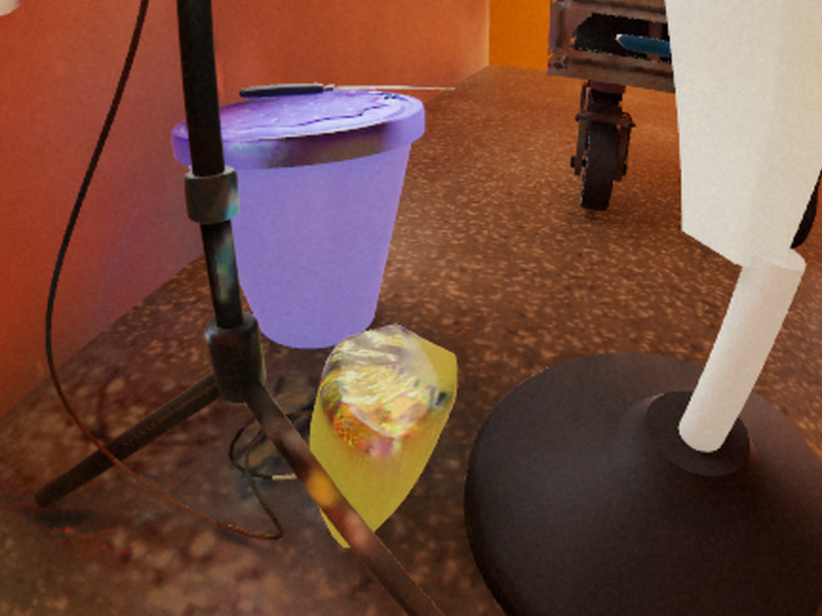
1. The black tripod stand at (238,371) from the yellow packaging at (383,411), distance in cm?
8.7
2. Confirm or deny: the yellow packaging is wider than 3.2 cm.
Yep.
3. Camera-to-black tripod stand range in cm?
28.3
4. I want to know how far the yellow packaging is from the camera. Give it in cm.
26.5
